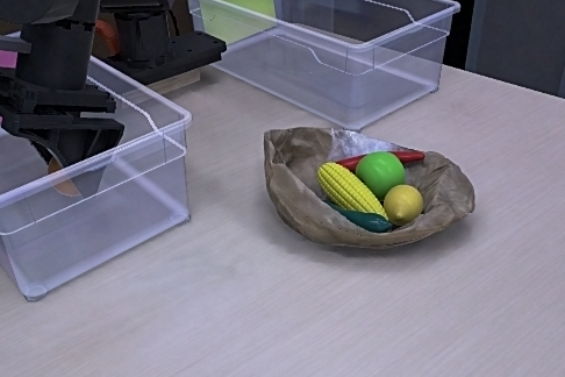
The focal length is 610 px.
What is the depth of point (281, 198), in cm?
50.7
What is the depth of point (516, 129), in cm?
65.6
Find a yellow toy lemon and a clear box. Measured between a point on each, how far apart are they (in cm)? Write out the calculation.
Yellow toy lemon: pixel (406, 203), depth ≈ 50.4 cm
Clear box: pixel (305, 36), depth ≈ 64.7 cm
Gap across the image ≈ 18.4 cm
Depth gap = 64.7 - 50.4 = 14.3 cm
Straight-line distance = √(gap across the image² + depth gap²) = √(18.4² + 14.3²) = 23.3 cm
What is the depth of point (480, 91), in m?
0.74
